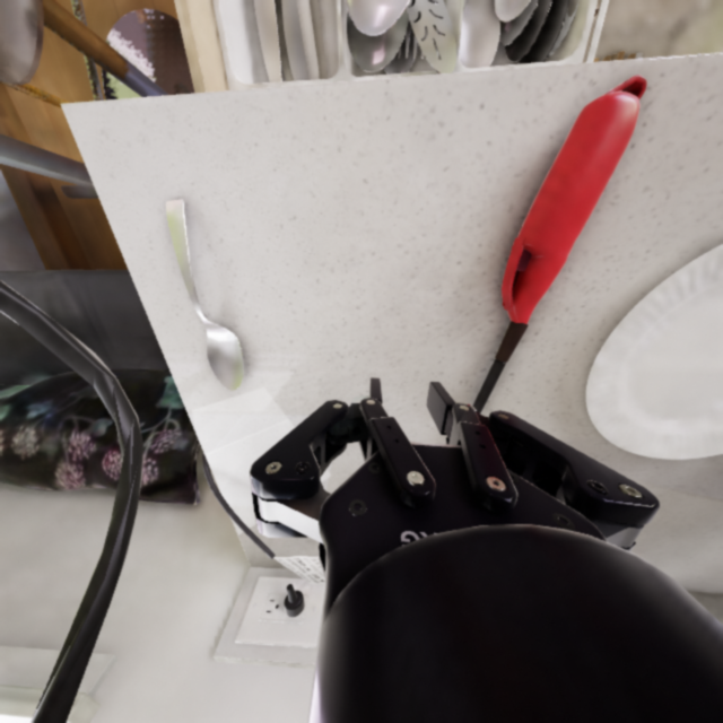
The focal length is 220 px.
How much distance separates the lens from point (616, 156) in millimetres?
141

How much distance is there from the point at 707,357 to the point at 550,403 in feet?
0.449

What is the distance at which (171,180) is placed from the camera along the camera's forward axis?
0.585 ft

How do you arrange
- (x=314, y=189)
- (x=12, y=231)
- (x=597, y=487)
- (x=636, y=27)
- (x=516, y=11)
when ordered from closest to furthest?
(x=597, y=487) < (x=314, y=189) < (x=516, y=11) < (x=636, y=27) < (x=12, y=231)

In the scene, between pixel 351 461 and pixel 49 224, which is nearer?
pixel 351 461

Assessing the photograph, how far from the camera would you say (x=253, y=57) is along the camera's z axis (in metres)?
0.258

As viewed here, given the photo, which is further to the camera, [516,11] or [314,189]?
[516,11]

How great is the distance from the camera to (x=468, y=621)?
0.028 meters

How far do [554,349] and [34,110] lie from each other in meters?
1.909

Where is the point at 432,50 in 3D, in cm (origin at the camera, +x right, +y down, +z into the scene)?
(6.9, -30.5, 21.4)

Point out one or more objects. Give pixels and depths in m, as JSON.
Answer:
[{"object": "red lighter", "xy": [595, 145], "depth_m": 0.137}, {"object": "spoon", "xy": [218, 340], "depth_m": 0.230}]

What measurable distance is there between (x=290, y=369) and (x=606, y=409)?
33.7 centimetres

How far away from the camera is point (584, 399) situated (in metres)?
0.237

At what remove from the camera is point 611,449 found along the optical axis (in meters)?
0.261

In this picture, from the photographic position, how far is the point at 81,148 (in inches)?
6.82

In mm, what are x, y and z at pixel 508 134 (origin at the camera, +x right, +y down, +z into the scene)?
(106, -162, 157)

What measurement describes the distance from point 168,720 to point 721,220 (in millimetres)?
790

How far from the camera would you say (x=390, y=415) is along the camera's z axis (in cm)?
25.9
